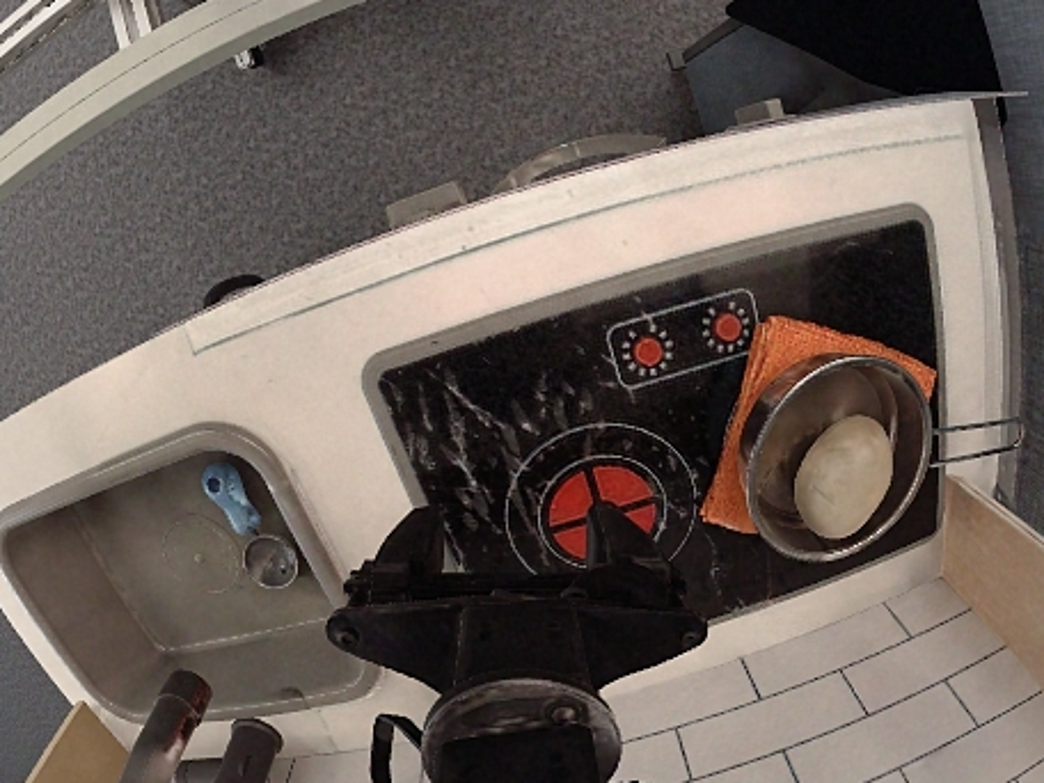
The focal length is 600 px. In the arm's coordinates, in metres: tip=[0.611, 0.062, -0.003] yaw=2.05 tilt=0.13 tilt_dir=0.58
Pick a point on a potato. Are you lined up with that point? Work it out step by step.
Potato: at (855, 491)
Spot straight below the gripper: (511, 467)
Offset right in the image ≈ 0.147 m
Offset up in the image ≈ 0.005 m (measured parallel to the ground, though from here the point appears below the landing spot)
Image right, in the arm's axes = (cos(yaw), sin(yaw)) = (cos(2.05), sin(2.05)) = (-0.461, 0.887)
Image up, in the arm's axes = (-sin(yaw), cos(yaw)) = (-0.887, -0.461)
Move = offset right × image right + offset up × image up = 0.147 × (-0.461, 0.887) + 0.005 × (-0.887, -0.461) = (-0.072, 0.128) m
New position = tip + move = (0.611, 0.062) + (-0.072, 0.128) = (0.539, 0.190) m
Length of the move = √((-0.072)² + 0.128²) = 0.147 m
Lined up (within 0.02 m)? 0.147 ≥ 0.02, so no
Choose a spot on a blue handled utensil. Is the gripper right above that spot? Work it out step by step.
Blue handled utensil: at (273, 564)
Spot straight below the gripper: (511, 467)
Offset right in the image ≈ -0.150 m
Offset up in the image ≈ -0.098 m
Image right, in the arm's axes = (cos(yaw), sin(yaw)) = (cos(2.05), sin(2.05)) = (-0.461, 0.887)
Image up, in the arm's axes = (-sin(yaw), cos(yaw)) = (-0.887, -0.461)
Move = offset right × image right + offset up × image up = -0.150 × (-0.461, 0.887) + (-0.098) × (-0.887, -0.461) = (0.156, -0.088) m
New position = tip + move = (0.611, 0.062) + (0.156, -0.088) = (0.767, -0.026) m
Length of the move = √(0.156² + (-0.088)²) = 0.179 m
Lined up (within 0.02 m)? 0.179 ≥ 0.02, so no
